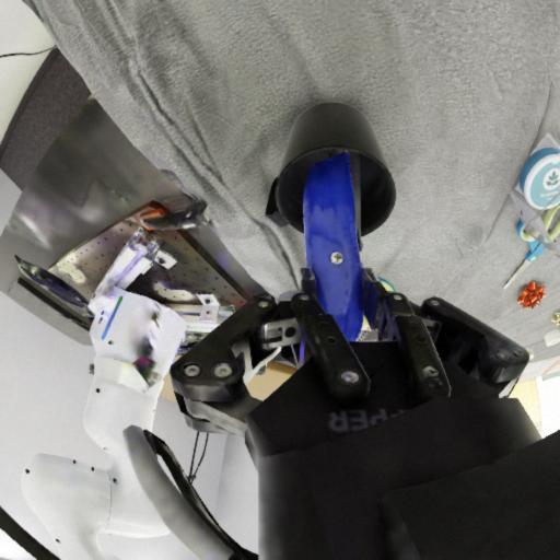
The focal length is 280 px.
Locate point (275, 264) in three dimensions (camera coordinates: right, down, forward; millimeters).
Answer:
(-7, -22, 385)

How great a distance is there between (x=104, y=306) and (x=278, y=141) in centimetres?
41.0

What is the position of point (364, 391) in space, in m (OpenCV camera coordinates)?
(0.023, 0.030, 0.068)

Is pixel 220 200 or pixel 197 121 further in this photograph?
pixel 220 200

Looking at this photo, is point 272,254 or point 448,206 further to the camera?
point 272,254

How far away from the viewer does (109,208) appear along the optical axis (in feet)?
1.148

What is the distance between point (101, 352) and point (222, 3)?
461mm

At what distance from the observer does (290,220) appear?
0.204m

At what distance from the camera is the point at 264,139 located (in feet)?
0.813

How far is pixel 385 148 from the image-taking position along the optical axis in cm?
24.3

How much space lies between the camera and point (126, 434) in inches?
1.92

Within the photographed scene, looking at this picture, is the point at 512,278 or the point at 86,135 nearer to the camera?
the point at 86,135

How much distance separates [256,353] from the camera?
0.406 ft

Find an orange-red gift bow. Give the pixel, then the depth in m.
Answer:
[535,296], 0.349 m

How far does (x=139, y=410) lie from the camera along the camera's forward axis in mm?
335

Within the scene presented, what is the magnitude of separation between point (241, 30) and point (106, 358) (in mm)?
430

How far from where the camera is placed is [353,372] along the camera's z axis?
0.241 ft

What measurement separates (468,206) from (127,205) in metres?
0.446
